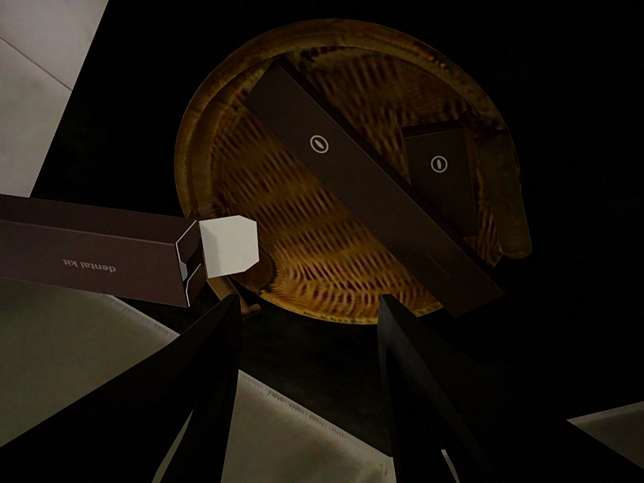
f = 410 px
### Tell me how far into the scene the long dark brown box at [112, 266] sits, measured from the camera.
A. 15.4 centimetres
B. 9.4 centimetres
A.

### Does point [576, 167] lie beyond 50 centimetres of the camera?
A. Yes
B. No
B.

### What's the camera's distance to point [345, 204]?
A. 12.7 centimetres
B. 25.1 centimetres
B.

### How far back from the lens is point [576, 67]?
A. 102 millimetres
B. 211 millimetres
B.

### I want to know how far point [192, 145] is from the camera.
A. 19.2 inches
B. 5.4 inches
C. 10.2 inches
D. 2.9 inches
C.

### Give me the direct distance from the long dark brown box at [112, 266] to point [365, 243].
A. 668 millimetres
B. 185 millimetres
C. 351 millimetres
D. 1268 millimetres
B.

